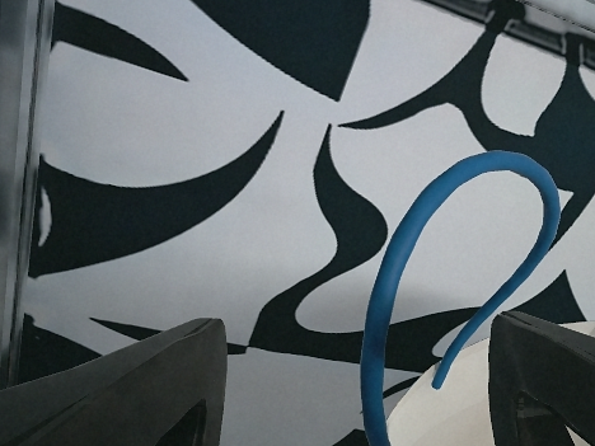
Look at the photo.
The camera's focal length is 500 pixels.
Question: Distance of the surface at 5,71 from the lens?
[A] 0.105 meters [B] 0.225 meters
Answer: B

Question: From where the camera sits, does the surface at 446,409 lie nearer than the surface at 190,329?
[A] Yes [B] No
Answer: B

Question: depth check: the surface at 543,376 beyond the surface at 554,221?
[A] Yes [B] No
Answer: B

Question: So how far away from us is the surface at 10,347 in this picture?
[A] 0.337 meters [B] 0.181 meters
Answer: A

